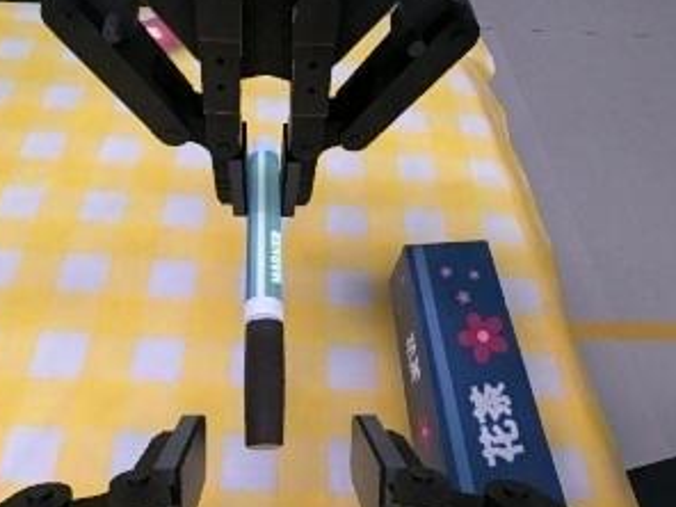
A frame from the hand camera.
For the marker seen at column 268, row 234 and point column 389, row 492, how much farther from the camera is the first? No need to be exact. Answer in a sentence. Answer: The extra depth of the marker seen at column 268, row 234 over point column 389, row 492 is 4 inches.
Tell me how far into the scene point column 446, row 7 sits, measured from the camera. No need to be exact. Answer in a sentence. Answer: Point column 446, row 7 appears at a camera distance of 6 inches.
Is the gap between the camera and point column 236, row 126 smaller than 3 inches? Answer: No
